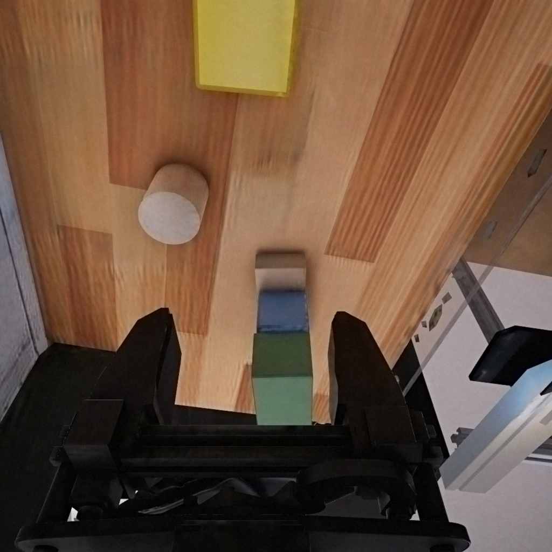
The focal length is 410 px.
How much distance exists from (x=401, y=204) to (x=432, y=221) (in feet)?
0.073

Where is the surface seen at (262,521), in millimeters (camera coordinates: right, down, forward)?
(-3, 52, 88)

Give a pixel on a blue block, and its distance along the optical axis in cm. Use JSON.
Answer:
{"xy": [272, 312], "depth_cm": 22.4}

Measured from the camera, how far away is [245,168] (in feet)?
0.677

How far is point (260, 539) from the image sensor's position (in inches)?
3.35

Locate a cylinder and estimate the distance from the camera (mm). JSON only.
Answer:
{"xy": [174, 210], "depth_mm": 187}

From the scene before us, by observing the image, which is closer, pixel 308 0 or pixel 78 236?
pixel 308 0

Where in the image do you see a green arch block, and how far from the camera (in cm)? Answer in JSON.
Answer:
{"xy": [290, 366], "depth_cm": 19.9}

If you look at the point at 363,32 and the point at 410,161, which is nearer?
the point at 363,32

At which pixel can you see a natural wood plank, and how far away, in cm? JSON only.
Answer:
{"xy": [274, 278], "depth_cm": 23.3}

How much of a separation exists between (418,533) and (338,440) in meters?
0.028

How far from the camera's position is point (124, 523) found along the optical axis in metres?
0.089

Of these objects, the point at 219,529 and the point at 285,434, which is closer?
the point at 219,529

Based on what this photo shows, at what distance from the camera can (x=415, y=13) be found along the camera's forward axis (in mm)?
164

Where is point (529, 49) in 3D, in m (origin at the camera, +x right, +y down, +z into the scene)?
(0.106, -0.094, 0.172)

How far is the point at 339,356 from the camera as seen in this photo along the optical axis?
12.3cm

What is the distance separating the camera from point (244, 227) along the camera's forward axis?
9.00 inches

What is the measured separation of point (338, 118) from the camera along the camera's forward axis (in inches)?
7.49

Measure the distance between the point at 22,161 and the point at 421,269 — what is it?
0.223 meters

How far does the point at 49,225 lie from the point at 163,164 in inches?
3.08

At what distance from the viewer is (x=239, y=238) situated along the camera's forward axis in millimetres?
233
